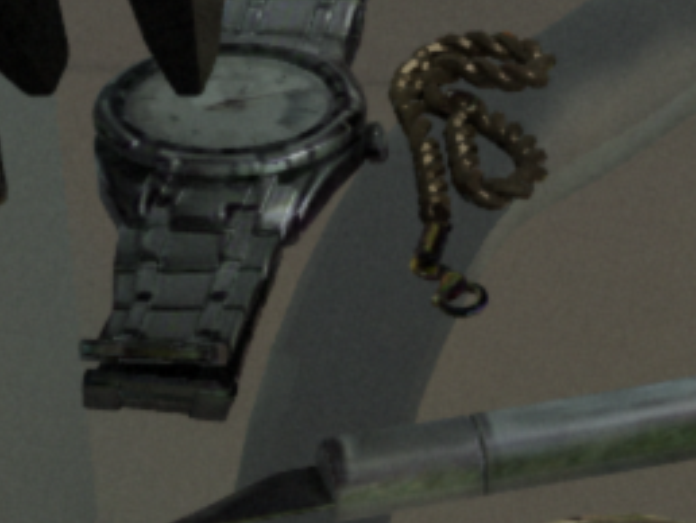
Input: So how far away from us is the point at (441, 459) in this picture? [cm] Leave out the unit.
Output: 82.0
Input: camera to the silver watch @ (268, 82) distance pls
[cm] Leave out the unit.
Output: 90.7
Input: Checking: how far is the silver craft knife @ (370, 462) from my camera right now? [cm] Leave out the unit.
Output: 81.8
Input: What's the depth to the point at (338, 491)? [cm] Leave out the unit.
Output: 81.7
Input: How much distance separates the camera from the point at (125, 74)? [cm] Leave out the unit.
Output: 90.8
